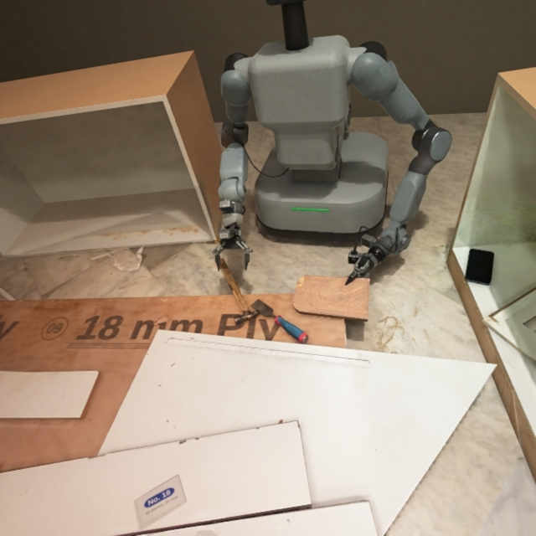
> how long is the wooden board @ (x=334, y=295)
About 25.1 cm.
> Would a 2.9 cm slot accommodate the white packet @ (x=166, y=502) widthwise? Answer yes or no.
No.
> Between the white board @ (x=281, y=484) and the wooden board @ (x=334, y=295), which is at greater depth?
The wooden board.
